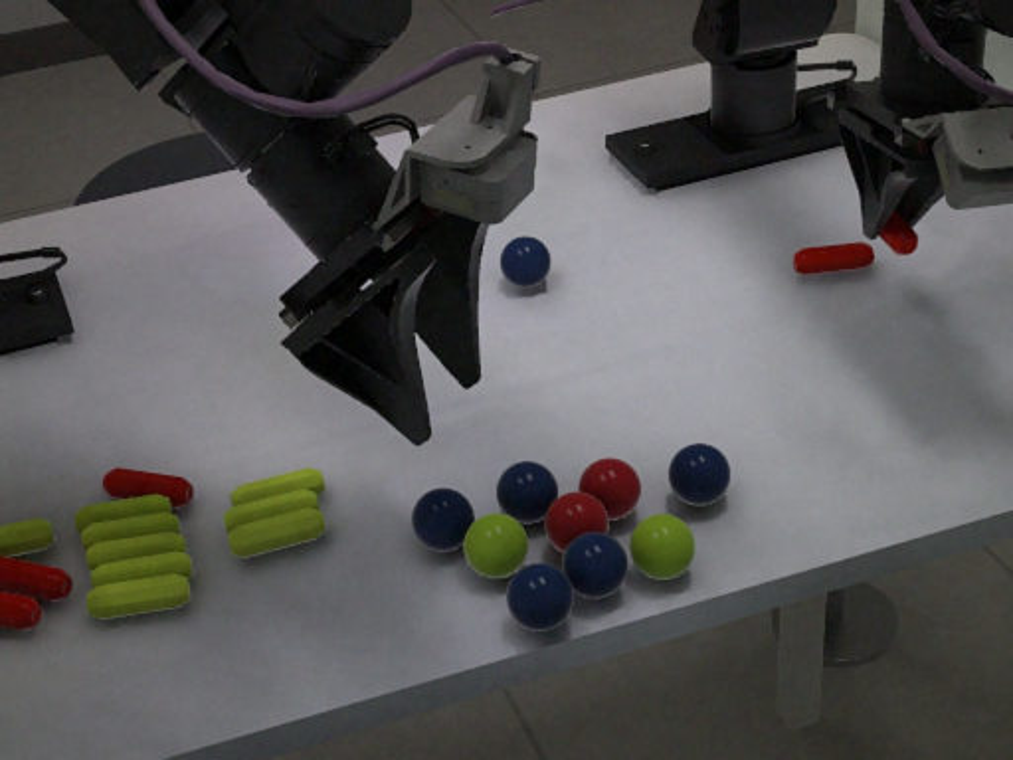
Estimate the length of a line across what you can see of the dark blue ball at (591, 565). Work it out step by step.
Real size ≈ 3.3 cm
Edge pixels: (561, 565), (627, 565)
Size in the image = 627 − 561 = 66 px
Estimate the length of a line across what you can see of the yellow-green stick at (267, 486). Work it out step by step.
Real size ≈ 5.1 cm
Edge pixels: (231, 491), (324, 480)
Size in the image = √((324 − 231)² + (491 − 480)²) = 94 px
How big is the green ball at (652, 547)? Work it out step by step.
Real size ≈ 3.4 cm
Edge pixels: (629, 547), (695, 547)
Size in the image = 695 − 629 = 66 px
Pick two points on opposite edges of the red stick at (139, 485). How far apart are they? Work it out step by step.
Real size ≈ 5.2 cm
Edge pixels: (102, 480), (193, 494)
Size in the image = √((193 − 102)² + (494 − 480)²) = 92 px
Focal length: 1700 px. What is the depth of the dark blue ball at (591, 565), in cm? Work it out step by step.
Depth = focal length × real size / size in the image = 1700 × 3.3 / 66 = 85.0 cm
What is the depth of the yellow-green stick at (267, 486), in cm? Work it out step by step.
Depth = focal length × real size / size in the image = 1700 × 5.1 / 94 = 92.2 cm
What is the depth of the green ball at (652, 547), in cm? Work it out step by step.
Depth = focal length × real size / size in the image = 1700 × 3.4 / 66 = 87.6 cm
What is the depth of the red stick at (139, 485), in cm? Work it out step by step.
Depth = focal length × real size / size in the image = 1700 × 5.2 / 92 = 96.1 cm
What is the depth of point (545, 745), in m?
1.785
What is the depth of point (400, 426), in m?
0.847
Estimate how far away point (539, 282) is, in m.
1.116
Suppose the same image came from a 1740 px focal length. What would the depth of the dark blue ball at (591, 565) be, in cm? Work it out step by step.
Depth = focal length × real size / size in the image = 1740 × 3.3 / 66 = 87.0 cm
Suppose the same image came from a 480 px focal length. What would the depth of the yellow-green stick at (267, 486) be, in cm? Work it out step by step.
Depth = focal length × real size / size in the image = 480 × 5.1 / 94 = 26.0 cm
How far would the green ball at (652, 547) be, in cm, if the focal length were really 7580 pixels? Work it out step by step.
Depth = focal length × real size / size in the image = 7580 × 3.4 / 66 = 390.5 cm
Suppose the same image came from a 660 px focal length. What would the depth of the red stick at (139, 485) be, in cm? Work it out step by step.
Depth = focal length × real size / size in the image = 660 × 5.2 / 92 = 37.3 cm
